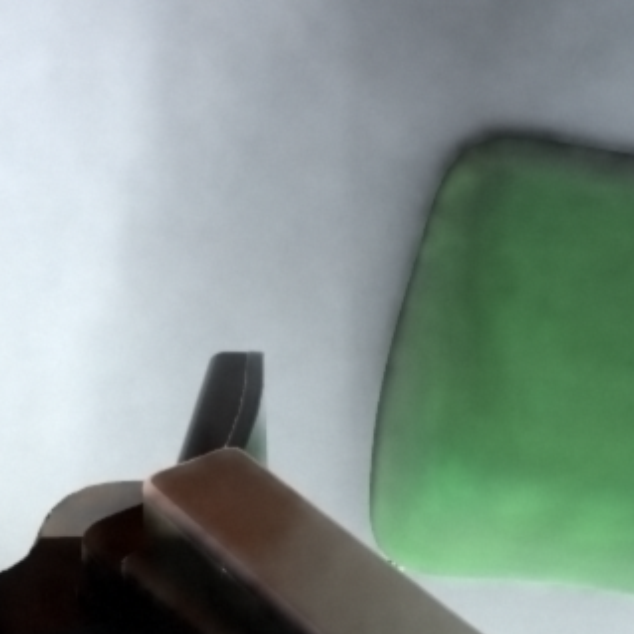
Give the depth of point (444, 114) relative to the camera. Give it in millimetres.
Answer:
267 millimetres
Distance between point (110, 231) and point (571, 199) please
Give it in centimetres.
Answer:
9.6 centimetres
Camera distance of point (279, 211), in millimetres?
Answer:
277 millimetres
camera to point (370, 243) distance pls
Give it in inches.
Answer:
11.0 inches
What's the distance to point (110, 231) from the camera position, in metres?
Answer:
0.281 metres
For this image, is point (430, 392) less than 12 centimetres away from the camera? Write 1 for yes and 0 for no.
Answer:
0
